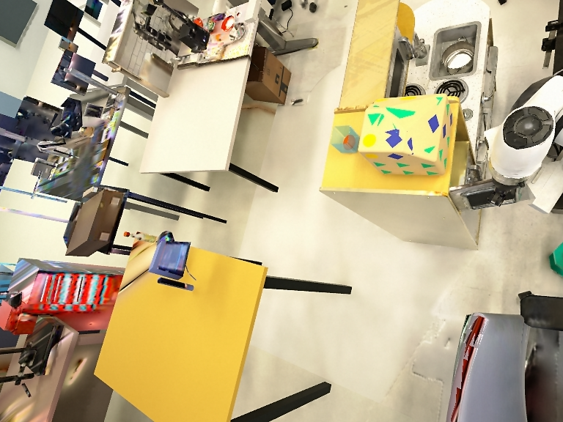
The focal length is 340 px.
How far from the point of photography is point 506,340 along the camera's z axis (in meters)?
0.823

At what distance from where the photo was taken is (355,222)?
206.6 cm

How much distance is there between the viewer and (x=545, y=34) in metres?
1.692

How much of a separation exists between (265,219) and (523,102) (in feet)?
6.604

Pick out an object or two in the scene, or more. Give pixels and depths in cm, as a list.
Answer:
- patterned cube block (420, 119): 77.6 cm
- silver pot (463, 60): 141.0 cm
- microwave door (396, 80): 115.0 cm
- translucent container (336, 132): 103.0 cm

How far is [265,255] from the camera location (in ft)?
7.892

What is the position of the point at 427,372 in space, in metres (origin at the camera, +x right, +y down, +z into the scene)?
(0.739, 0.817, 1.652)

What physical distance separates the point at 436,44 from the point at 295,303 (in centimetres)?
163.8

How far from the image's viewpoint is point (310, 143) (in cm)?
241.3

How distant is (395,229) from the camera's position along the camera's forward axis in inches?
59.90

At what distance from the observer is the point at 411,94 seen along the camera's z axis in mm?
1438

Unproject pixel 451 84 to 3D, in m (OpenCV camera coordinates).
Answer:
(0.701, -0.521, 1.339)

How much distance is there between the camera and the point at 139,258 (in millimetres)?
1666

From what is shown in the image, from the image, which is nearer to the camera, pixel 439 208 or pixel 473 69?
pixel 439 208

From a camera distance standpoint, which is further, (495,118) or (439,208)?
(495,118)

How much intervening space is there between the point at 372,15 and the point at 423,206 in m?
0.692

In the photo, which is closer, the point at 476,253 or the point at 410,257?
the point at 476,253

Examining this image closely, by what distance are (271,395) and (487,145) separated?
2005 mm
